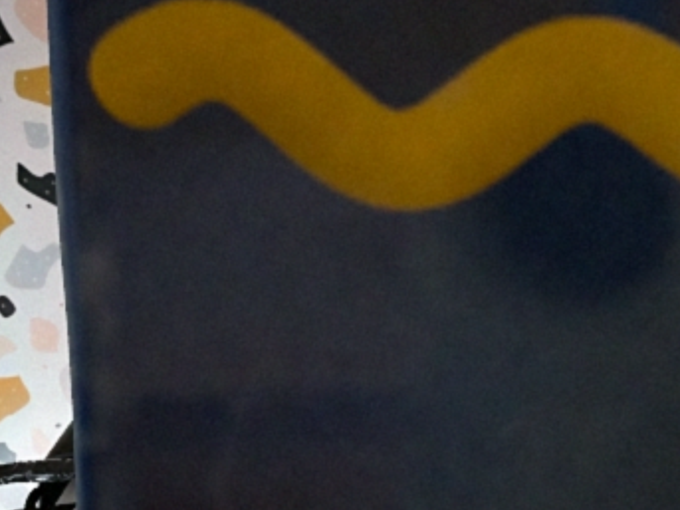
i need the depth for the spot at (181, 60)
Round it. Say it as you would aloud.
Three inches

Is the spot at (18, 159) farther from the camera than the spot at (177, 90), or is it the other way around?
The spot at (18, 159)

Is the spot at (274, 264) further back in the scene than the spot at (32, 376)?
Nope

